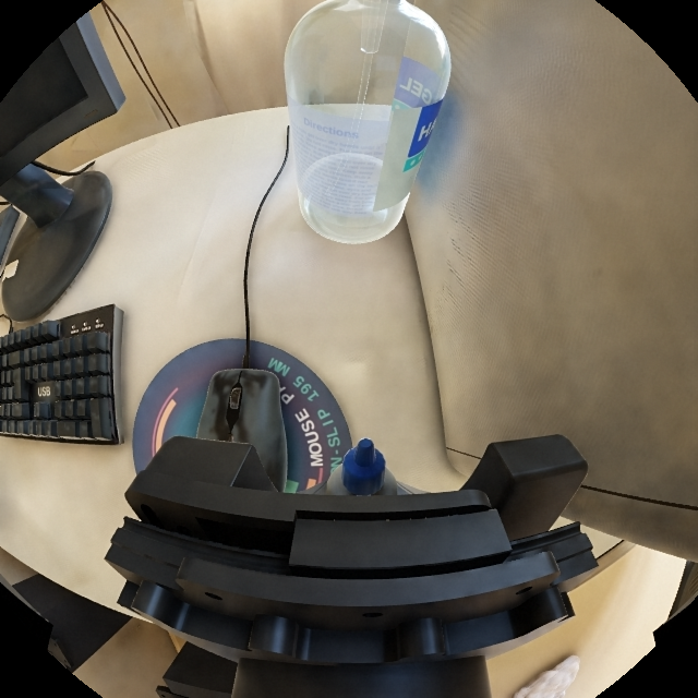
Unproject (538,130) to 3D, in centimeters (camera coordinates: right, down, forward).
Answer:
(7.2, -8.3, 7.3)

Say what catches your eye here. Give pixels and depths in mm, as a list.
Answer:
- black keyboard [55, 375]: 179 mm
- clear plastic bottle [347, 48]: 82 mm

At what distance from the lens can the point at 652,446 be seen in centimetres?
4.7

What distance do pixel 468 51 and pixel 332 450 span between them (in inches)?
10.83

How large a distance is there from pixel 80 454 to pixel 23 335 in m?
0.152

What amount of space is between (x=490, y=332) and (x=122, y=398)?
0.293 m

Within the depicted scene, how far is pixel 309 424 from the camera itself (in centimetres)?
21.5

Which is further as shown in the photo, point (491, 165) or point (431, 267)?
point (431, 267)

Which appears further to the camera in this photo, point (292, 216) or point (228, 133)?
point (228, 133)

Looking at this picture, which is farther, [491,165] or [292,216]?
[292,216]

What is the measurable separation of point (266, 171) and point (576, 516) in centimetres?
36.4

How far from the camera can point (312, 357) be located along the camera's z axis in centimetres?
22.9

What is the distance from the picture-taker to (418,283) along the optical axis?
0.248 metres

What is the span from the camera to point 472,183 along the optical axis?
13.2cm

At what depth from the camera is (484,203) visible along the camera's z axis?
0.412 ft

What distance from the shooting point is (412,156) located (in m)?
0.155

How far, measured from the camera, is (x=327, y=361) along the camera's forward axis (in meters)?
0.229

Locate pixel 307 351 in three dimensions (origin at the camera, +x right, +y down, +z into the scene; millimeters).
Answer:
(-33, 2, 229)
